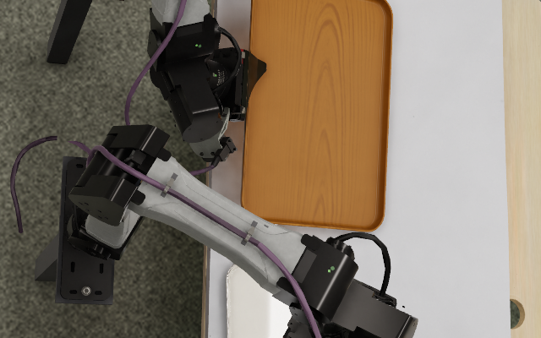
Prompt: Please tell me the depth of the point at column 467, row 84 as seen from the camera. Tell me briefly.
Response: Close to 1.74 m.

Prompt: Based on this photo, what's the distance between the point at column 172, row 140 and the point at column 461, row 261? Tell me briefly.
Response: Just about 0.81 m.

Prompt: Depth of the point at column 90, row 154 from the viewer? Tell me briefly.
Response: Roughly 1.15 m from the viewpoint.

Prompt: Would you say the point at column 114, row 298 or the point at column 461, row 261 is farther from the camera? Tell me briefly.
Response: The point at column 114, row 298 is farther.

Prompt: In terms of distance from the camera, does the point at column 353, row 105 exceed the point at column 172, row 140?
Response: No.

